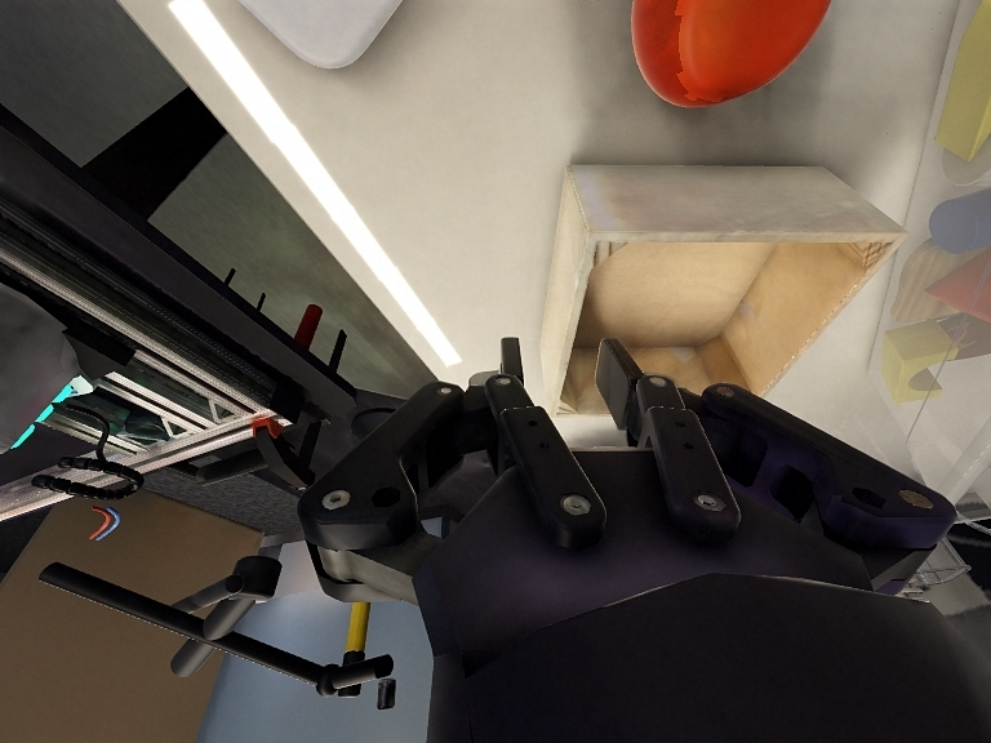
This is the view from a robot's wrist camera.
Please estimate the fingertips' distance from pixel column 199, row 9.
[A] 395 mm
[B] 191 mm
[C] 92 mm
[B] 191 mm
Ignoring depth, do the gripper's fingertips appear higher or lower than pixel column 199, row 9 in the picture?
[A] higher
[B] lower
[B] lower
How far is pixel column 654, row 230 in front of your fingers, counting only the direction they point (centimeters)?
1.0 cm.
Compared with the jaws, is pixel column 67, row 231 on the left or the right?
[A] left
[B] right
[A] left
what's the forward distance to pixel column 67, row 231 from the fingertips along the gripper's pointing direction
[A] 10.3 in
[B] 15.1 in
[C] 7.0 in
[C] 7.0 in
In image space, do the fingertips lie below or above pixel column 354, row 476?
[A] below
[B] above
[B] above
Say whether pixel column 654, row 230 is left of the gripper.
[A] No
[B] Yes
[A] No
